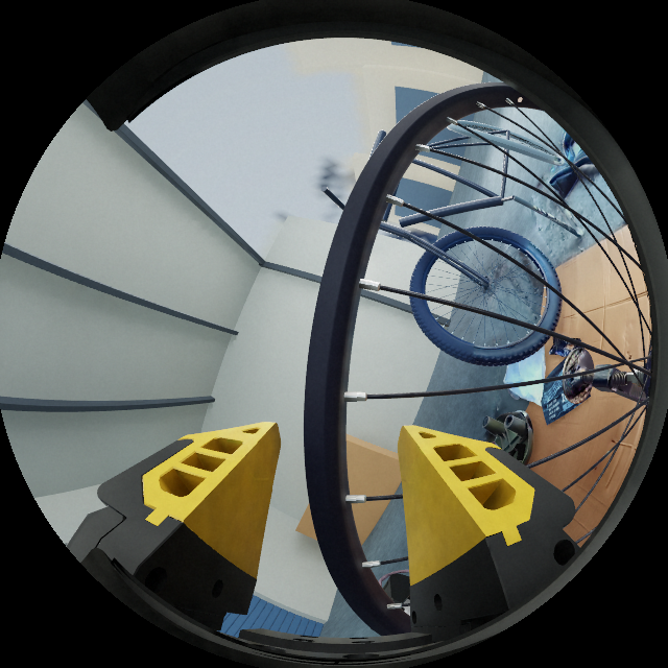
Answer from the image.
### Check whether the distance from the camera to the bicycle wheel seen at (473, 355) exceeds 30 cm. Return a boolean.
true

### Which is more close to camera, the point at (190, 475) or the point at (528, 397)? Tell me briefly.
It's the point at (190, 475).

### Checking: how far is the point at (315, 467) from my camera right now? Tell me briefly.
8.0 cm or so.

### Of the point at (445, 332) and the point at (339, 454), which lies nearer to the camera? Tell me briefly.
That's the point at (339, 454).

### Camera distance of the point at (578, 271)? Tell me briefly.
It's roughly 51.1 cm from the lens.

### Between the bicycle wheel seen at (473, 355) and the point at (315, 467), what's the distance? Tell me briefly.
approx 81.0 cm

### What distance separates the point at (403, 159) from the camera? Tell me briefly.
Depth: 9.7 cm.

